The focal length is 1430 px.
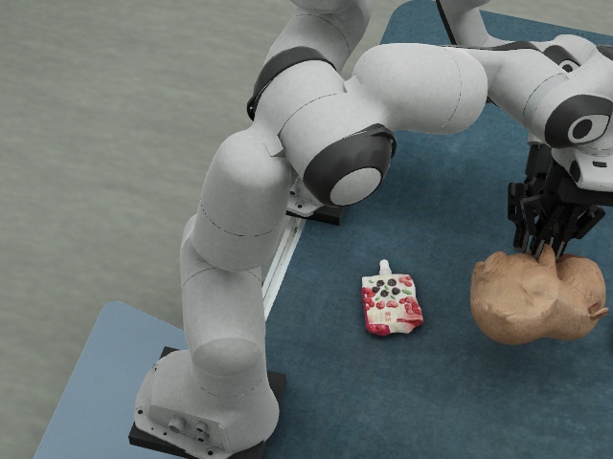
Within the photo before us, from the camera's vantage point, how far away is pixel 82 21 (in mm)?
3840

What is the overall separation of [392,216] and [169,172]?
1.143 m

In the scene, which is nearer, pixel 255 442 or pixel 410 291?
pixel 255 442

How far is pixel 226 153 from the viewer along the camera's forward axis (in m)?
1.734

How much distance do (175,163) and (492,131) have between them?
1139 millimetres

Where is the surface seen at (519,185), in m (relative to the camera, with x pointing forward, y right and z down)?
(2.196, 0.328, -0.069)

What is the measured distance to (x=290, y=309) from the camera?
237.4 cm

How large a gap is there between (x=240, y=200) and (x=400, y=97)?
0.756 ft

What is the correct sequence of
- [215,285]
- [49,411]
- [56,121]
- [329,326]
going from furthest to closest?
1. [56,121]
2. [49,411]
3. [329,326]
4. [215,285]

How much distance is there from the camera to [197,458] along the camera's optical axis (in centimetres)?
219.5

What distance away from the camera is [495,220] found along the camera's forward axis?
8.149ft

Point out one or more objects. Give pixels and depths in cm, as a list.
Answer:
- plush capybara [544,283]: 212.3 cm

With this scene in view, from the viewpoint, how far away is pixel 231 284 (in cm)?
190.8

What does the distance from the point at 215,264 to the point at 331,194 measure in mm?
223

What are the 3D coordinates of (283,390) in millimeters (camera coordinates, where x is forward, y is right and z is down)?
(2279, -36, 257)

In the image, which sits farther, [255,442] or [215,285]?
[255,442]

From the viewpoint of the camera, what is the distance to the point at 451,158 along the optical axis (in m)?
2.570

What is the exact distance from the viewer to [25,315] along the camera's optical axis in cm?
326.6
